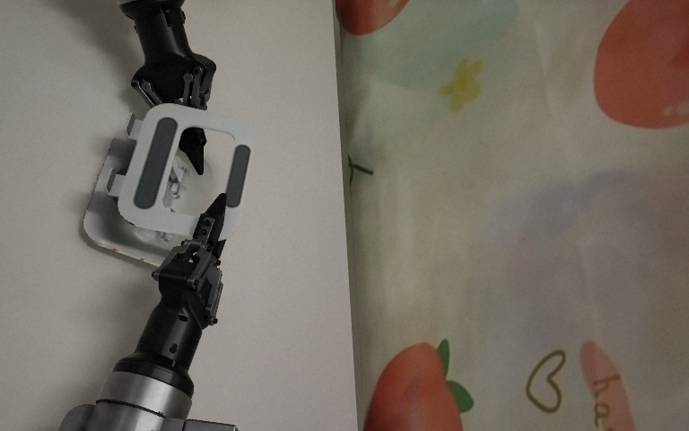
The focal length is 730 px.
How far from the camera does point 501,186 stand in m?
0.824

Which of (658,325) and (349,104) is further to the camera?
(349,104)

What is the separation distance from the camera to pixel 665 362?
60.7 cm

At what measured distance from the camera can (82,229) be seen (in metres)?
0.730

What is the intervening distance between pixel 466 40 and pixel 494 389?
16.85 inches

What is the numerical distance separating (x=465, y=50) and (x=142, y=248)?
0.461m

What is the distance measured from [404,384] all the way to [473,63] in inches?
15.69

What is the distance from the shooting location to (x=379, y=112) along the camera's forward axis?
1.017m

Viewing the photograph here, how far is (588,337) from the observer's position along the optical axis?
684 mm

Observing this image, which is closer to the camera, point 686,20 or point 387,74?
point 686,20

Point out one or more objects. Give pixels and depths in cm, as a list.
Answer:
- white tablet stand [137, 169]: 72.0 cm

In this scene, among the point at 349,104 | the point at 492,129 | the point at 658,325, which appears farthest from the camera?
the point at 349,104

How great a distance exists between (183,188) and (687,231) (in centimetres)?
50.7

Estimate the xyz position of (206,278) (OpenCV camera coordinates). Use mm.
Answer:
(-126, 58, 672)

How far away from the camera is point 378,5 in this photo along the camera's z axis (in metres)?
1.058

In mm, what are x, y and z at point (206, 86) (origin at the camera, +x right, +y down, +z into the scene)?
(-149, -140, 794)

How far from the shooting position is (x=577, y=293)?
0.710m

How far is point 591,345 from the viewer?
67.8 centimetres
